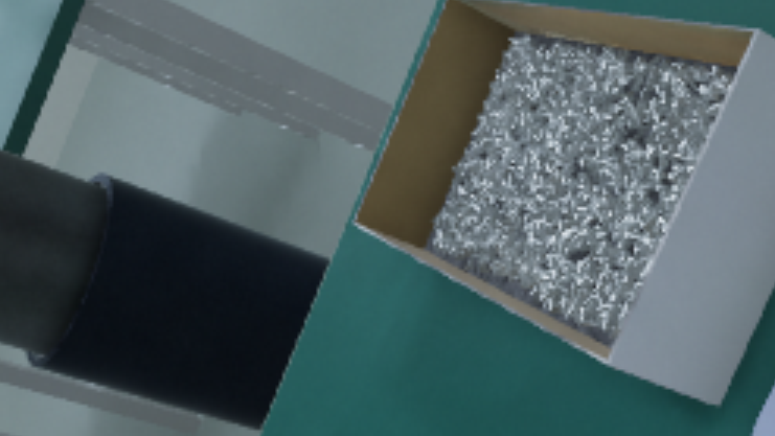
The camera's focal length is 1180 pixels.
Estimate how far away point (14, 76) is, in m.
1.509
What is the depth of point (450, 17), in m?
0.468
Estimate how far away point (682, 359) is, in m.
0.326
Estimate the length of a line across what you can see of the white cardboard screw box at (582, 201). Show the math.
Real size ≈ 10.6 cm
Opposite edges: (529, 319), (666, 19)
Apparent size = √((666 - 529)² + (319 - 19)²) = 330 px
